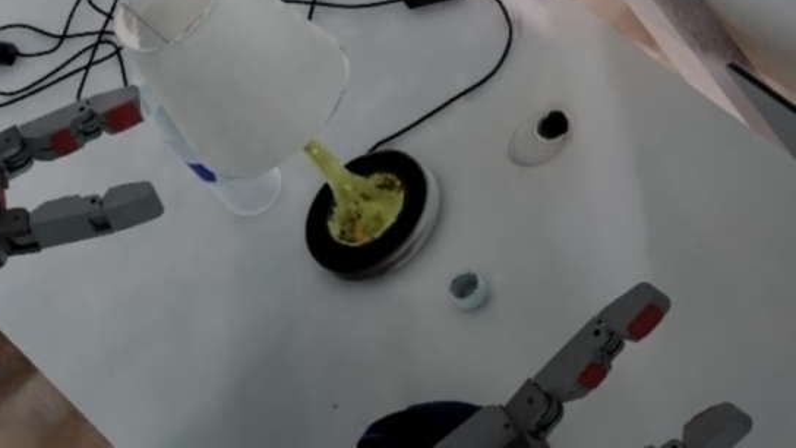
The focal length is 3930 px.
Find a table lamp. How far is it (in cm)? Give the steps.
Pixel: (253, 107)
Edges: (221, 175), (337, 39)
Size in the image = sqrt((337 - 221)**2 + (175 - 39)**2) = 179 px
Physical size ~ 16.1 cm
Depth = focal length * physical size / size in the image = 3930 * 16.1 / 179 = 353.5 cm
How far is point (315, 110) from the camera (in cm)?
348.7
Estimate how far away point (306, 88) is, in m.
3.479
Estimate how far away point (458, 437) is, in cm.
318.1
